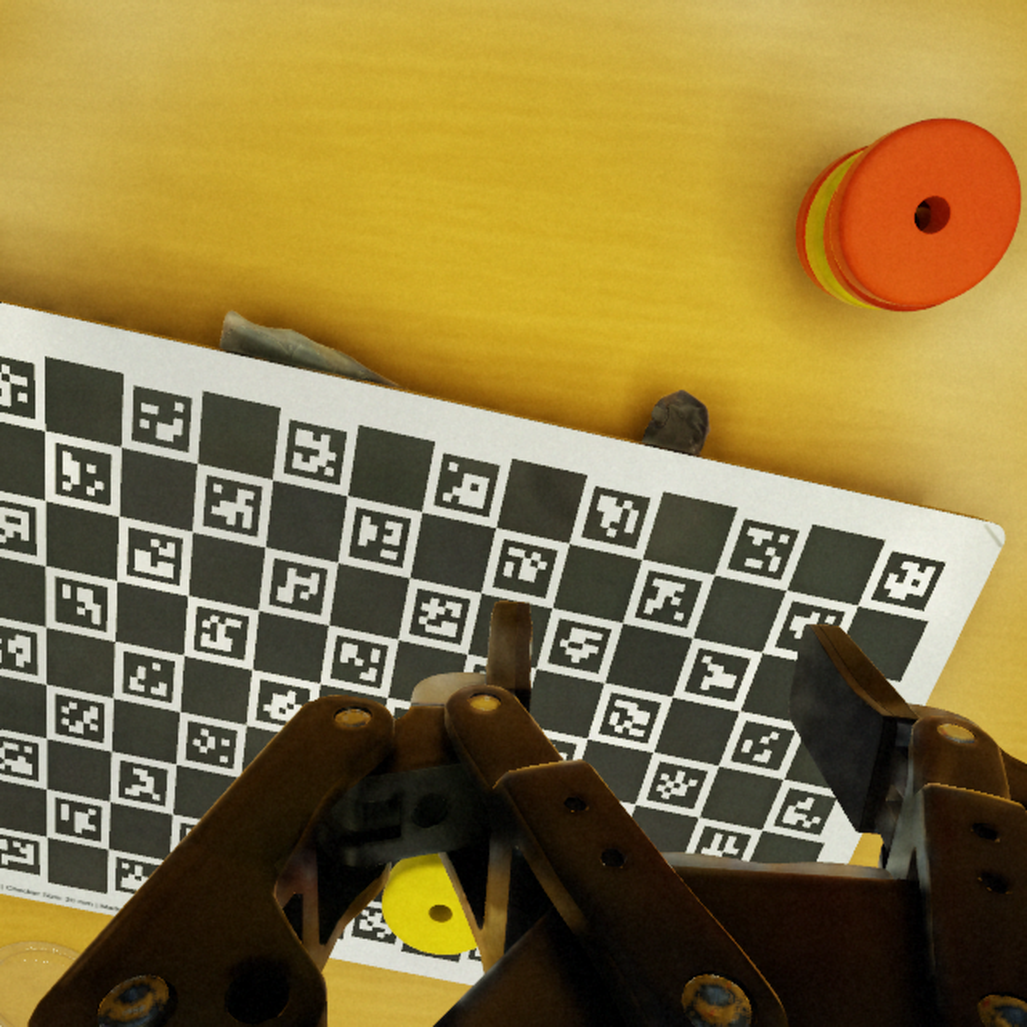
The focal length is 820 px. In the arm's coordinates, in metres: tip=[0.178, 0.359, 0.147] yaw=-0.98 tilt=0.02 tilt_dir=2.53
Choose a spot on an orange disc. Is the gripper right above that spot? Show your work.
Orange disc: pixel (981, 172)
Spot straight below the gripper: (631, 560)
Gap right in the image ≈ 0.060 m
Gap up in the image ≈ 0.099 m
Image right, in the arm's axes = (cos(yaw), sin(yaw)) = (cos(-0.98), sin(-0.98)) = (0.557, -0.830)
Image up, in the arm's axes = (-sin(yaw), cos(yaw)) = (0.830, 0.557)
Move = gap right × image right + gap up × image up = 0.060 × (0.557, -0.830) + 0.099 × (0.830, 0.557) = (0.116, 0.005) m
Goal = tip + move = (0.178, 0.359) + (0.116, 0.005) = (0.294, 0.364) m
Distance to move = √(0.116² + 0.005²) = 0.116 m
Lined up (within 0.02 m)? 0.116 ≥ 0.02, so no
